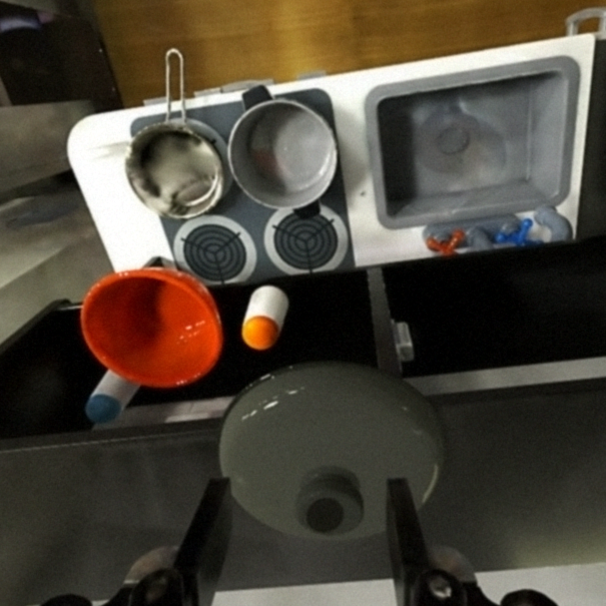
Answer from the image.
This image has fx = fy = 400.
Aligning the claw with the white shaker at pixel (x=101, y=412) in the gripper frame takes 7.5 inches to the left and 2.9 inches down.
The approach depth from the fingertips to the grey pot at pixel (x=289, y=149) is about 15.3 inches.
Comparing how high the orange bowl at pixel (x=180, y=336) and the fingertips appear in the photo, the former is higher.
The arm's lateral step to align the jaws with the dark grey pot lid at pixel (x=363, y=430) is 0.9 inches to the right.
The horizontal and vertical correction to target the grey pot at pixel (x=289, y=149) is 1.9 inches to the left and 6.8 inches up.
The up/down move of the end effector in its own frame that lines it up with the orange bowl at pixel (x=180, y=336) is 0.7 inches down.
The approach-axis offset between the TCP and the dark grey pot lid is 1.6 inches.
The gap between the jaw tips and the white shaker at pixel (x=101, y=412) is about 11.1 inches.
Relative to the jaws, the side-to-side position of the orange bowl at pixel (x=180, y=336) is 5.2 inches to the left.
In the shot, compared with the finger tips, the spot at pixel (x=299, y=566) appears lower.
